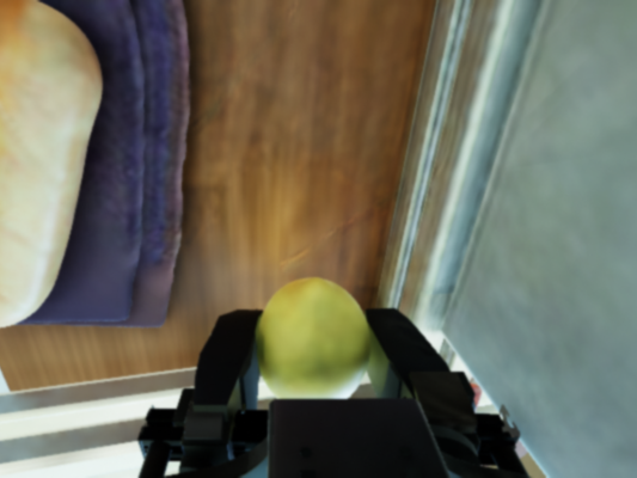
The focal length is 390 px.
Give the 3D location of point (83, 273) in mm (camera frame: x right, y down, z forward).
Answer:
(-87, 13, 139)

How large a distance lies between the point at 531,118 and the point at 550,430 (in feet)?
0.284

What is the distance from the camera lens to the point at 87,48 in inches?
3.77

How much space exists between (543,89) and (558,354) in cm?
7.1

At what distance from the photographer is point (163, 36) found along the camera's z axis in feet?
0.377

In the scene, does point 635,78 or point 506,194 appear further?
point 506,194

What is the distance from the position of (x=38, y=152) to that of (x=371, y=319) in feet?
0.363

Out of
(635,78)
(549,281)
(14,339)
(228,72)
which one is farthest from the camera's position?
(14,339)

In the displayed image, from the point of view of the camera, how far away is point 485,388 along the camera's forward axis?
0.135 m

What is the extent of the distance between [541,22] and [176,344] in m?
0.183

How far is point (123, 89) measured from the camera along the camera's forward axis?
11.4 centimetres

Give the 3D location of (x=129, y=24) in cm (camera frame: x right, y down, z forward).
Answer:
(-5.4, -6.1, 10.7)

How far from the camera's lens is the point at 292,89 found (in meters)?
0.139

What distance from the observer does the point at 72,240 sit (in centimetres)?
13.2

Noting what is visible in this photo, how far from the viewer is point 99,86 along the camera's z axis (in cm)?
10.2

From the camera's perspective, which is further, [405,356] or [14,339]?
[14,339]

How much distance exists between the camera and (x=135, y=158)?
0.125 meters
